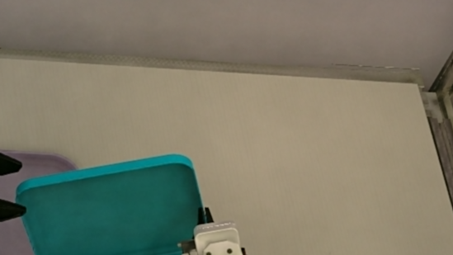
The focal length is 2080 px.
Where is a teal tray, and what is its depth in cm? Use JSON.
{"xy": [125, 199], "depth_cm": 213.0}
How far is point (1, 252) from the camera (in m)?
2.335
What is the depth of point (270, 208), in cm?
249.6
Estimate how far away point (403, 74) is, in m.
2.720
